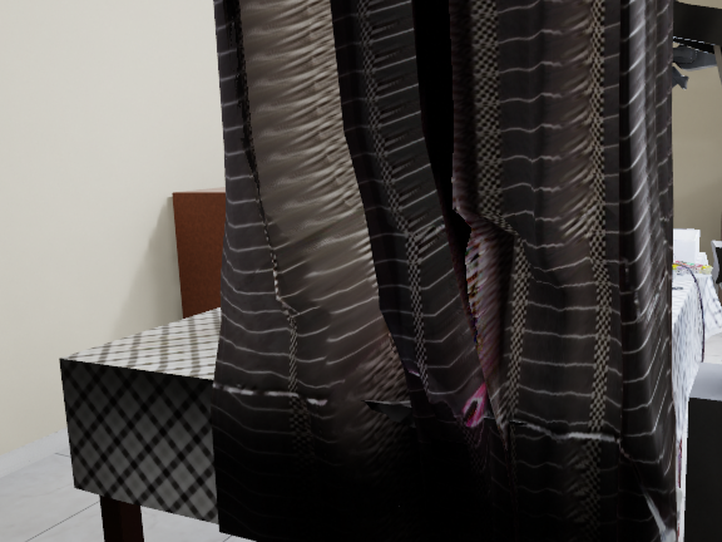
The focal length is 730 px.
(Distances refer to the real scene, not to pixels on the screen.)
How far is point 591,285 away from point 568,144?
0.461 feet

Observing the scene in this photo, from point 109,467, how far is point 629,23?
2.905ft

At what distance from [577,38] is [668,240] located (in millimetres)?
208

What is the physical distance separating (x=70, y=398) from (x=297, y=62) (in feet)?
1.955

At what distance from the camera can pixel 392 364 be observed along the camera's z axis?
0.843m

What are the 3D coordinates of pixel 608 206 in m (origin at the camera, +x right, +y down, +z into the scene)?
(0.240, -0.062, 0.698)

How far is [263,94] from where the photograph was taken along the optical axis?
2.752 ft

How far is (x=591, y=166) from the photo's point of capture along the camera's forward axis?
700 millimetres

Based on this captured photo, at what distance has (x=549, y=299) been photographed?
0.730m

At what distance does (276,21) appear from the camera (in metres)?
0.833

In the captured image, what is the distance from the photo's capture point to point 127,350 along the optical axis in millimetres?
1100

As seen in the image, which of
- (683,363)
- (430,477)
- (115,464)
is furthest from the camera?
(683,363)

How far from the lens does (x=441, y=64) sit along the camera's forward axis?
72.0 cm

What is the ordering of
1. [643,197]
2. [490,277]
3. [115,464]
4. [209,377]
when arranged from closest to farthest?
[643,197]
[490,277]
[209,377]
[115,464]

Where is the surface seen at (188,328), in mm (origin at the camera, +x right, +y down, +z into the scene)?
(-283, 94, 1222)

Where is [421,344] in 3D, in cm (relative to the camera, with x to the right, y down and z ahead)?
(6.5, 7.8, 77.4)

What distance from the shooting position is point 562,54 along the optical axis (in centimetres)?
66.3

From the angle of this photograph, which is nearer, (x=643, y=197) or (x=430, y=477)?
(x=643, y=197)

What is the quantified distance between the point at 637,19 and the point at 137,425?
31.51 inches

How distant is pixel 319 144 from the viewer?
0.853 m

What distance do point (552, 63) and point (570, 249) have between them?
17.4cm

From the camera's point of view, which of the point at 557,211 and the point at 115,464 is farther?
the point at 115,464
